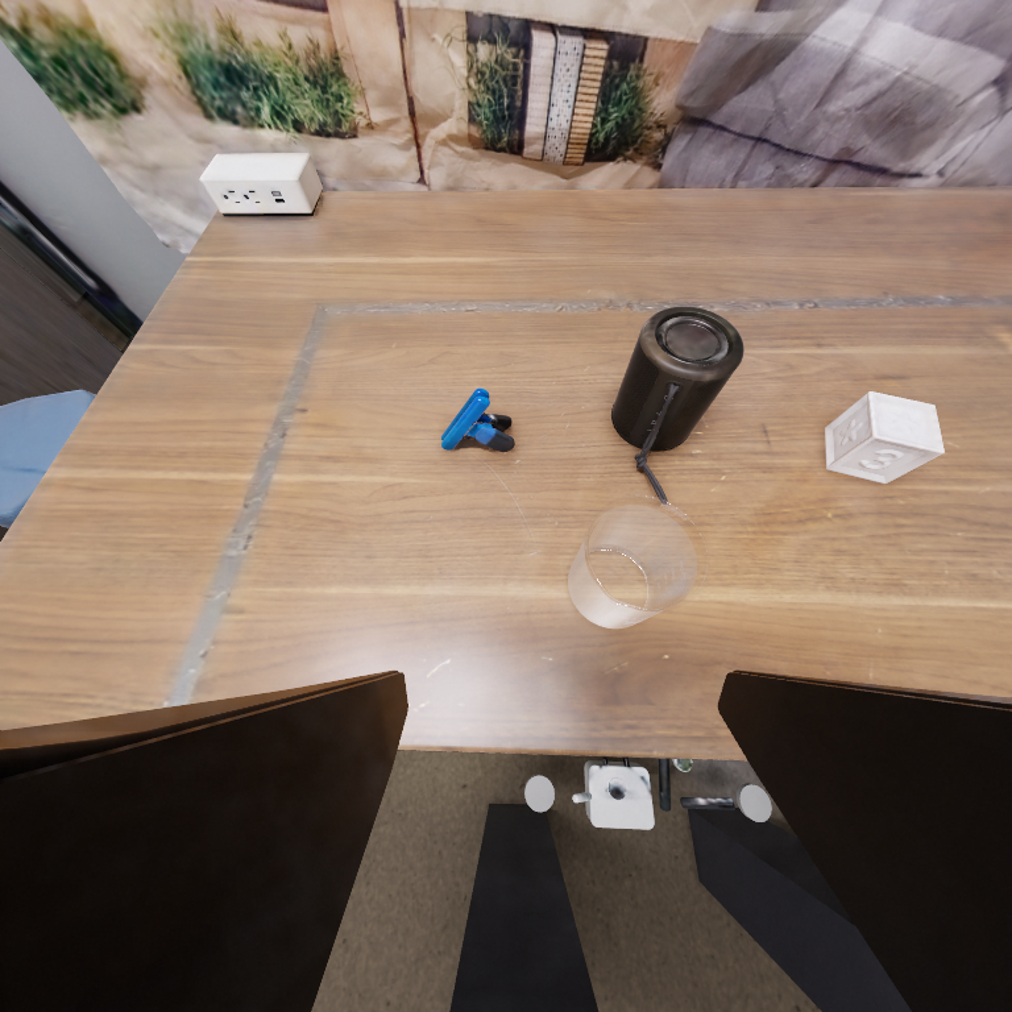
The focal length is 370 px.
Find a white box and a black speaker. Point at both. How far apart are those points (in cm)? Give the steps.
White box: at (878, 442), depth ≈ 31.1 cm
Black speaker: at (683, 369), depth ≈ 27.5 cm
Offset across the image ≈ 18.8 cm
Depth offset = 31.1 − 27.5 = 3.6 cm
Distance = √(offset across the image² + depth offset²) = √(18.8² + 3.6²) = 19.1 cm
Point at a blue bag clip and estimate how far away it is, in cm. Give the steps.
Pixel: (485, 427)
Edges: (453, 419), (512, 420)
Apparent size = √((512 − 453)² + (420 − 419)²) = 59 px
Physical size ≈ 5.9 cm
Depth = focal length × physical size / apparent size = 370 × 5.9 / 59 = 37.0 cm
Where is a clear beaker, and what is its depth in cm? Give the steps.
Pixel: (638, 535)
Edges: (568, 582), (702, 532)
Apparent size = √((702 − 568)² + (582 − 532)²) = 143 px
Physical size ≈ 10.1 cm
Depth = focal length × physical size / apparent size = 370 × 10.1 / 143 = 26.1 cm
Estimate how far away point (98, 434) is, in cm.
38.5
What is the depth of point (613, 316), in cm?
45.0
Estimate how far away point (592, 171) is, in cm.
56.1
